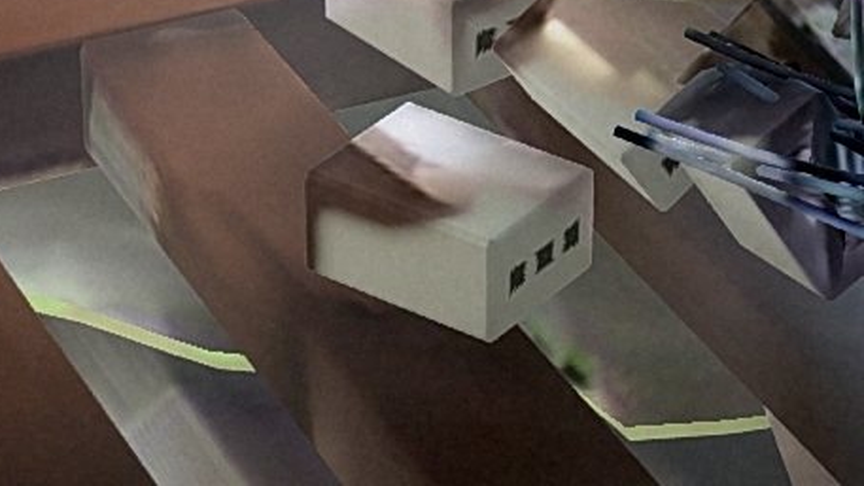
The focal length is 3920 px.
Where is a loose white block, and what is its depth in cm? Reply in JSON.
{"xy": [441, 225], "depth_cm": 52.6}
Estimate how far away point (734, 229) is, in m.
0.55
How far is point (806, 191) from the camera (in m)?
0.52
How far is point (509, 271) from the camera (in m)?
0.53
